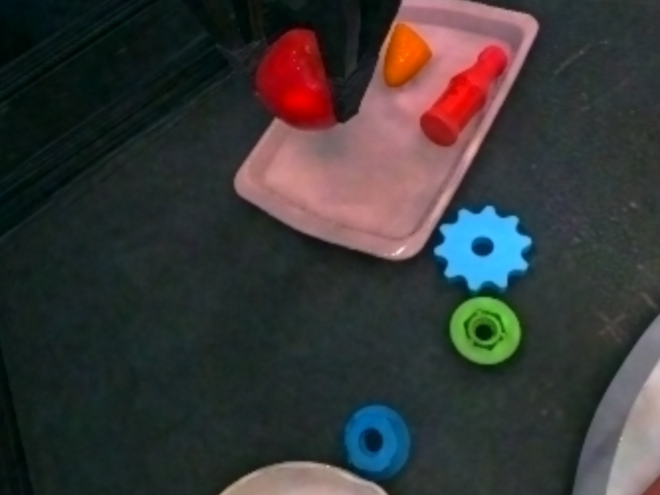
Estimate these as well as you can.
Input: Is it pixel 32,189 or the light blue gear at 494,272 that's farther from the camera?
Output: Pixel 32,189
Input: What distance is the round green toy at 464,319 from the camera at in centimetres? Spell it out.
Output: Nineteen centimetres
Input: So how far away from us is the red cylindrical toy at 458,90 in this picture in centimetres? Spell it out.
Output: Twenty-four centimetres
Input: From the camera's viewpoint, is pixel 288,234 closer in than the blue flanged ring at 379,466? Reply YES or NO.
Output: NO
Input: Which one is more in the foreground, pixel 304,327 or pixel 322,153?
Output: Pixel 304,327
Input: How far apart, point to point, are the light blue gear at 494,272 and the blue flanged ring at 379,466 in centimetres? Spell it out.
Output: Eleven centimetres
